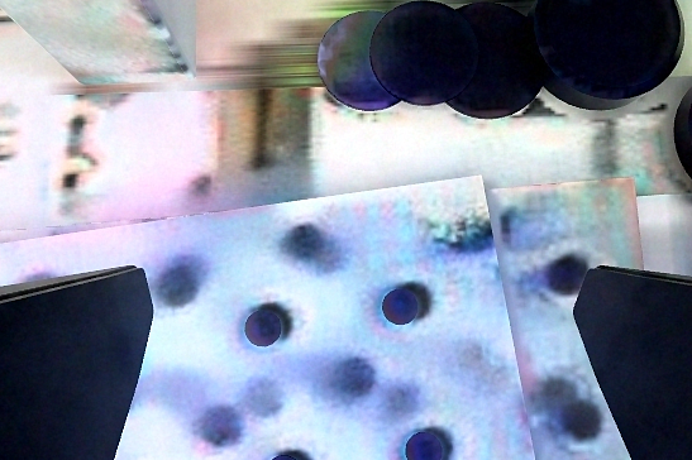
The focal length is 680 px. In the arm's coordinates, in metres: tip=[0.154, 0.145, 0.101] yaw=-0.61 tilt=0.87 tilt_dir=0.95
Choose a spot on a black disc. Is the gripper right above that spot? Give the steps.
Black disc: at (500, 95)
Going straight down, the gripper lands at: (338, 301)
Error right in the image ≈ 0.065 m
Error up in the image ≈ 0.082 m
Image right, in the arm's axes = (cos(yaw), sin(yaw)) = (cos(-0.61), sin(-0.61)) = (0.820, -0.573)
Image up, in the arm's axes = (-sin(yaw), cos(yaw)) = (0.573, 0.820)
Move = error right · image right + error up · image up = 0.065 · (0.820, -0.573) + 0.082 · (0.573, 0.820) = (0.100, 0.030) m
Goal = tip + move = (0.154, 0.145) + (0.100, 0.030) = (0.254, 0.175) m
Distance to move = √(0.100² + 0.030²) = 0.104 m
Lined up (within 0.02 m)? 0.104 ≥ 0.02, so no
